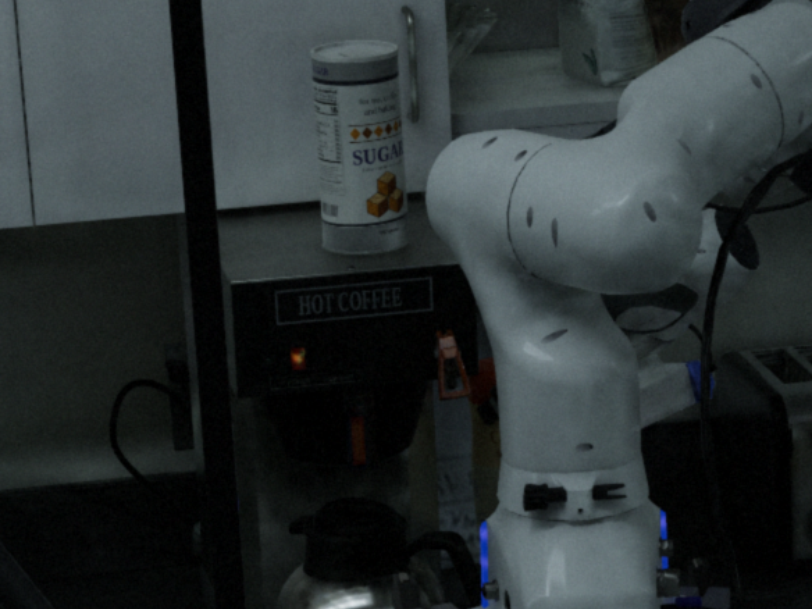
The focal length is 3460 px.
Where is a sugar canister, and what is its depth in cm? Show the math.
Position in the image: (355, 166)
Opposite edges: (353, 40), (366, 254)
Size in pixels = √((366 − 353)² + (254 − 40)²) = 214 px
Actual size ≈ 19.5 cm
Depth = focal length × actual size ÷ size in pixels = 3460 × 19.5 ÷ 214 = 315.3 cm
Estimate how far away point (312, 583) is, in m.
3.225
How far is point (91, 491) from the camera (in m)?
3.621
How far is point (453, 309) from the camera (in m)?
3.105
